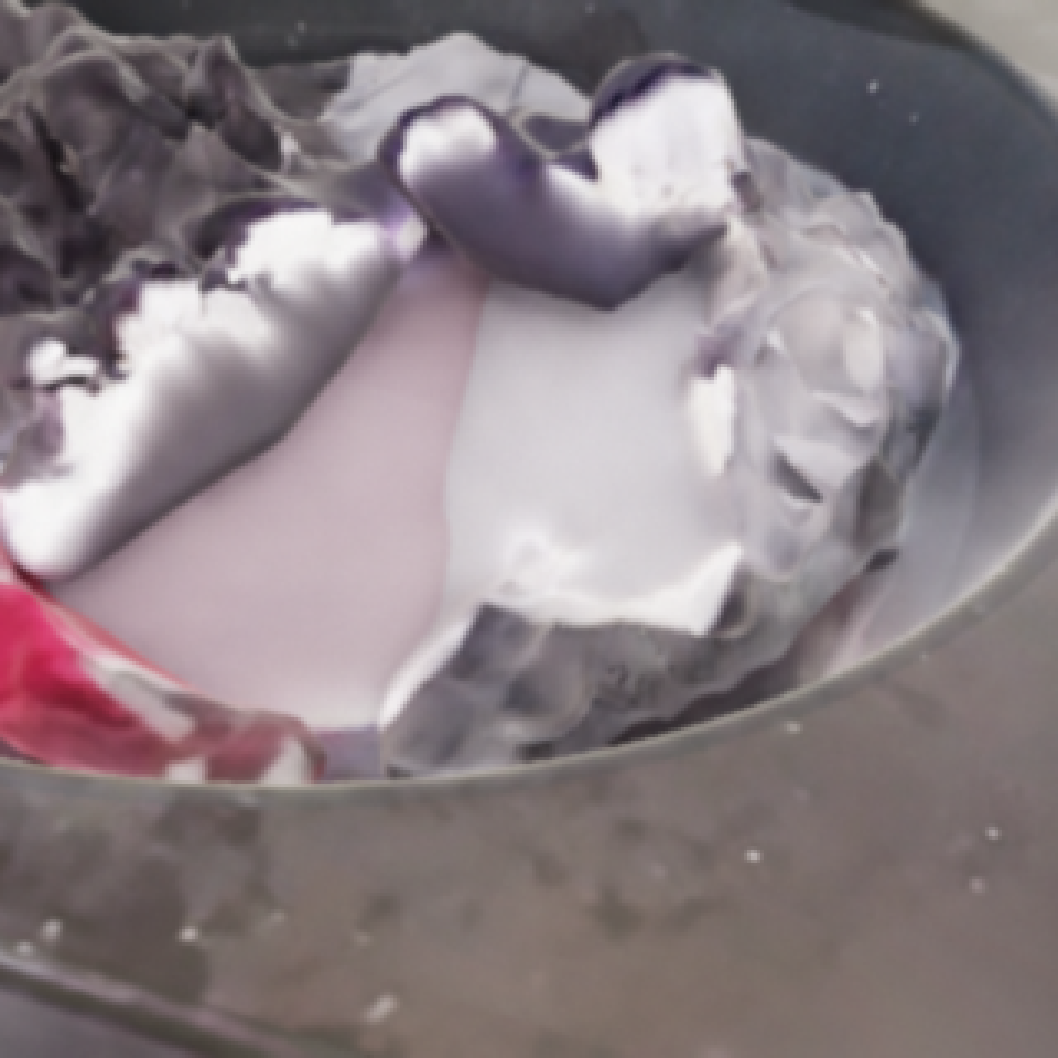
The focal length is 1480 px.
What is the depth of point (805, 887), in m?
0.257
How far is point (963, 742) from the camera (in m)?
0.283
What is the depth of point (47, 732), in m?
0.346
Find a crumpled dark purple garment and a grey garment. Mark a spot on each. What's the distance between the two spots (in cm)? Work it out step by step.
Crumpled dark purple garment: at (626, 176), depth ≈ 44.4 cm
Grey garment: at (603, 477), depth ≈ 45.5 cm
Difference across the image ≈ 9.0 cm
Depth difference = 45.5 - 44.4 = 1.1 cm
Distance = √(difference across the image² + depth difference²) = √(9.0² + 1.1²) = 9.1 cm
